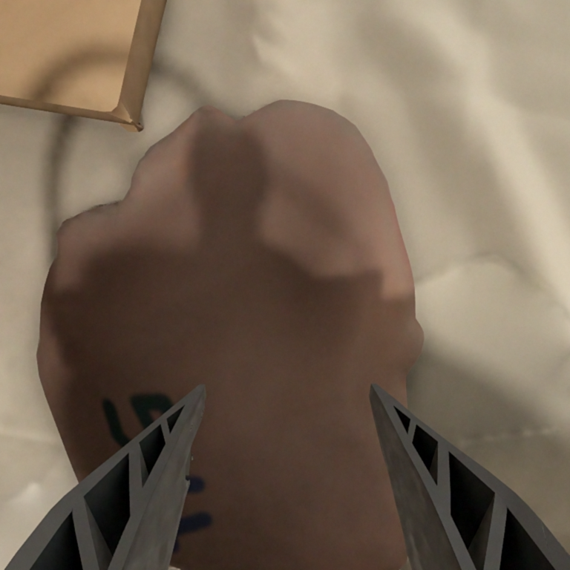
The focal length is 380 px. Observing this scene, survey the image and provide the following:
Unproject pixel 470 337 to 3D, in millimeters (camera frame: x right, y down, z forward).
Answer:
(90, 25, 184)

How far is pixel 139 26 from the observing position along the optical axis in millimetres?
147

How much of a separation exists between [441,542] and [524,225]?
0.168m

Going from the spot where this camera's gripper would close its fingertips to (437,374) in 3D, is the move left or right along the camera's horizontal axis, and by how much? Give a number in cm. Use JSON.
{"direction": "right", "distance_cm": 7.3}

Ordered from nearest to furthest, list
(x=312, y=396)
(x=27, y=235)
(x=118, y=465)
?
(x=118, y=465)
(x=312, y=396)
(x=27, y=235)

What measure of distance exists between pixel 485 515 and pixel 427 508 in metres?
0.012

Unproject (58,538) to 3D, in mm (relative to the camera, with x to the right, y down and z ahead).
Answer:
(-37, 41, 62)

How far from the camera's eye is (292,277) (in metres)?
0.152

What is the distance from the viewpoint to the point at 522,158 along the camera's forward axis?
18.5cm

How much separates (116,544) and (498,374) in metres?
0.175

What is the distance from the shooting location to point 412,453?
3.02 inches

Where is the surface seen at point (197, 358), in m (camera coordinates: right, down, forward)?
(-0.035, 0.029, 0.152)

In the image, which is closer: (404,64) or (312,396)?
(312,396)

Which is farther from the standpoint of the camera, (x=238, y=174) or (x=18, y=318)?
(x=18, y=318)

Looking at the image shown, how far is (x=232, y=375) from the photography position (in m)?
0.152

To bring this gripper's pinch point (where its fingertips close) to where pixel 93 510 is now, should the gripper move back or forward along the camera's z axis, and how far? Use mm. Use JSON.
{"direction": "back", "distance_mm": 33}

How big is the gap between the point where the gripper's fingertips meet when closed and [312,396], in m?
0.052

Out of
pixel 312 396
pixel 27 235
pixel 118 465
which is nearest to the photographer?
pixel 118 465

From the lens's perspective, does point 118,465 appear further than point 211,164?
No

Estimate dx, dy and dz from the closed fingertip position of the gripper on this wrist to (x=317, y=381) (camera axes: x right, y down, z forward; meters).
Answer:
(0.012, 0.010, 0.049)

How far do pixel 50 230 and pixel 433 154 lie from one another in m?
0.187

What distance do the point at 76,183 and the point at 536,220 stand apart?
0.729 feet

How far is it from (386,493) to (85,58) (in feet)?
0.659

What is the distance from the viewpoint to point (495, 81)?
0.184 m

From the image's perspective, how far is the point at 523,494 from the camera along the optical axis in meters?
0.185

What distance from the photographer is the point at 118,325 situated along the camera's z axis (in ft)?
0.511

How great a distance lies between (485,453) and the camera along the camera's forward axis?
0.606 ft
